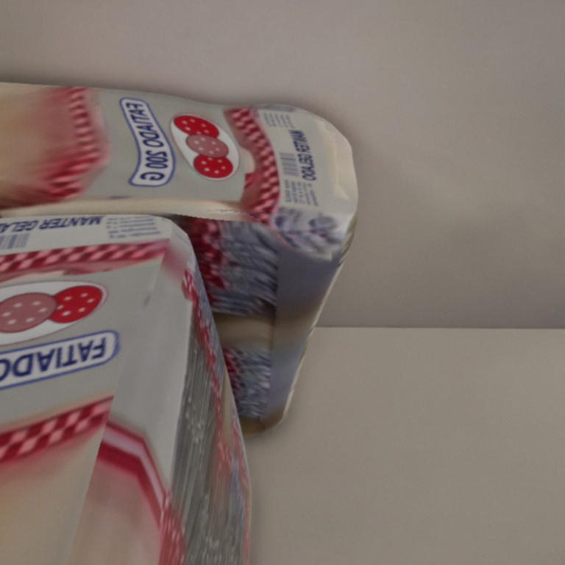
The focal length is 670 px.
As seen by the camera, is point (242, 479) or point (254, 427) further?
point (254, 427)

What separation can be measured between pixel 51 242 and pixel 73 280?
3.1 centimetres

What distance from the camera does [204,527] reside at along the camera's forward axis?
0.26m

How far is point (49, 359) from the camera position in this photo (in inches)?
8.47

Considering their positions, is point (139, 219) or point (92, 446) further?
point (139, 219)

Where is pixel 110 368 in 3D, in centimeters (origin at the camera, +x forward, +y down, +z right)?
(19.9, 2.6, -5.1)

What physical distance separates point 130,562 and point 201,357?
12.3cm

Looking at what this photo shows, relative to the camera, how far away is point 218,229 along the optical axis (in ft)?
1.08

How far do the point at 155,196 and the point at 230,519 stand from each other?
16.3cm

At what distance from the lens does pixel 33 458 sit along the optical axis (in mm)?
179

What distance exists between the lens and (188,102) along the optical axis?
1.282 ft

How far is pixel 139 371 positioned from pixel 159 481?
33 mm

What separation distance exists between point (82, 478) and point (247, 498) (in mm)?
232

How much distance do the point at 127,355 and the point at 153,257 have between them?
0.07 m

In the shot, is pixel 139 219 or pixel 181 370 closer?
pixel 181 370

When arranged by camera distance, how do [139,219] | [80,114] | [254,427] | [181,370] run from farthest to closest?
[254,427] → [80,114] → [139,219] → [181,370]

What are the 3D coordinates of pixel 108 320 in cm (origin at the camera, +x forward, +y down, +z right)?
(22.3, 1.3, -5.8)

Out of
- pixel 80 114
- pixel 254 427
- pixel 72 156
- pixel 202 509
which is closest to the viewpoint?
pixel 202 509

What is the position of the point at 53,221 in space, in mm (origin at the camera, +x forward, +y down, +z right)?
(289, -26, -99)

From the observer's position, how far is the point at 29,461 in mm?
179

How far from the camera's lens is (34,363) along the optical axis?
21.5 centimetres

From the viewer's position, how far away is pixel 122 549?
6.18 inches

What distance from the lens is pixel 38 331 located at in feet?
0.76
